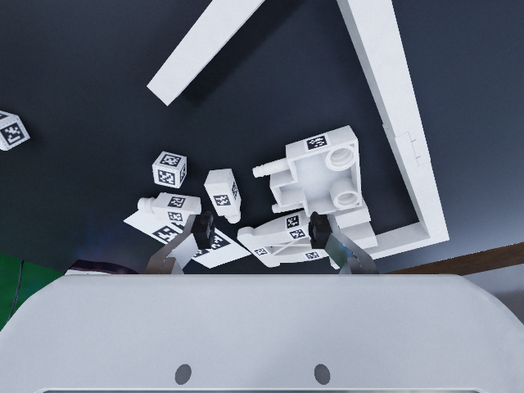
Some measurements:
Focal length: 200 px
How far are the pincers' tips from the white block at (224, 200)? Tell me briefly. 131 millimeters away.
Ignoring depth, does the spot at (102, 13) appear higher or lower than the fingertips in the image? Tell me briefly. The spot at (102, 13) is higher in the image.
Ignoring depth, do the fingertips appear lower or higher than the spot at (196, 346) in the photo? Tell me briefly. The fingertips are higher in the photo.
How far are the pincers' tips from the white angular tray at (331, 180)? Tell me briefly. 156 millimeters away.
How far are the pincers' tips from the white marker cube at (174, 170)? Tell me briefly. 144 millimeters away.
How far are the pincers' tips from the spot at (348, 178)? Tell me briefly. 166 millimeters away.
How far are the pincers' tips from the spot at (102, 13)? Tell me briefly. 209 millimeters away.
